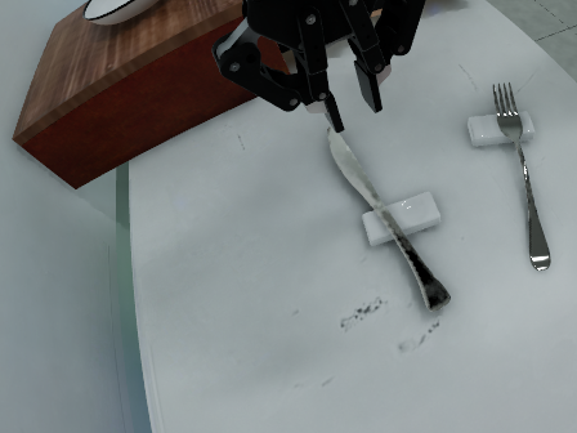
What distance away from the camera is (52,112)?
42.6 centimetres

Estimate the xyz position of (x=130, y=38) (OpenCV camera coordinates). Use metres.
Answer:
(-0.203, -0.227, 0.435)

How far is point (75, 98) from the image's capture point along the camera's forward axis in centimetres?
42.1

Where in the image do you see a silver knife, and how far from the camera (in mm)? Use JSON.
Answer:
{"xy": [428, 288], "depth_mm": 309}

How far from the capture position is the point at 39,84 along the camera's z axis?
1.595 ft

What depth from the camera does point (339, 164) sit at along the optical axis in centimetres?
39.5

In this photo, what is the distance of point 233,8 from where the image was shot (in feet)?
1.272

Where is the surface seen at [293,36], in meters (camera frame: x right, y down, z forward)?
(0.003, -0.096, 0.194)

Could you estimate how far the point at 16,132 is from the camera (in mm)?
440

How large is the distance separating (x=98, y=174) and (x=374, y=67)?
1.529 ft

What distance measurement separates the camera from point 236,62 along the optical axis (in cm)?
19.2

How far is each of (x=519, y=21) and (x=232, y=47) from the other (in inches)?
52.84

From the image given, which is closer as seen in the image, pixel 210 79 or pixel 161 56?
pixel 161 56

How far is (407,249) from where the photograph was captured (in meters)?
0.329

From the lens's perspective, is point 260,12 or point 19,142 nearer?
point 260,12

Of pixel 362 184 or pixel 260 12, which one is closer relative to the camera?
pixel 260 12

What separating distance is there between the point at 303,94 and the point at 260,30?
0.187 feet

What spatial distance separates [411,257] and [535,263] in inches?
4.59

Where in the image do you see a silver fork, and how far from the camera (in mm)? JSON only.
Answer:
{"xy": [537, 242], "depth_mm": 304}
